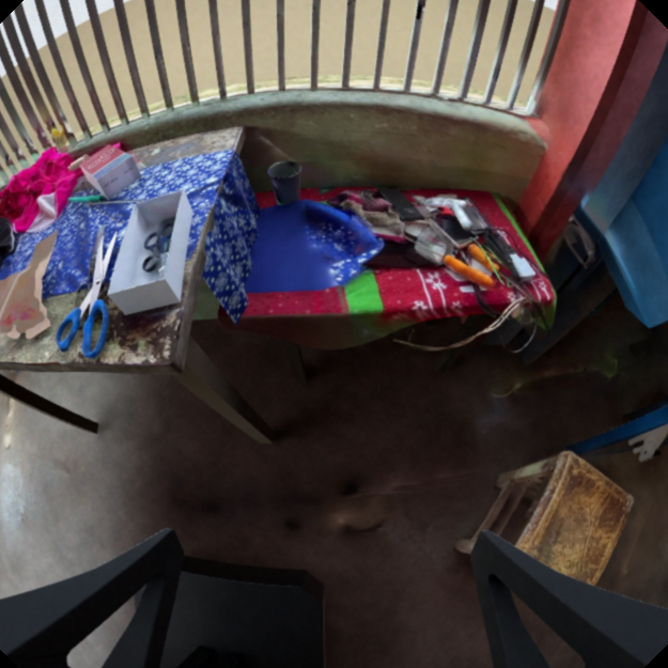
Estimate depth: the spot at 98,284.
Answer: 14.5 inches
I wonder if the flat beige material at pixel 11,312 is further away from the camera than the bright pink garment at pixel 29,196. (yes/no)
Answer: No
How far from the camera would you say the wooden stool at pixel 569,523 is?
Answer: 22.4 inches
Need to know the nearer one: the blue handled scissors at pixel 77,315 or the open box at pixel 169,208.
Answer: The blue handled scissors
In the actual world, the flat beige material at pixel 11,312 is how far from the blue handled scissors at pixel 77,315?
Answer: 6.9 inches
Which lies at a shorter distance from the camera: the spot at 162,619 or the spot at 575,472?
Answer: The spot at 162,619
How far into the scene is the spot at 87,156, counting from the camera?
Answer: 21.4 inches
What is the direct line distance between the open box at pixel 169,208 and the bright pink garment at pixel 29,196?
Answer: 22.1 inches
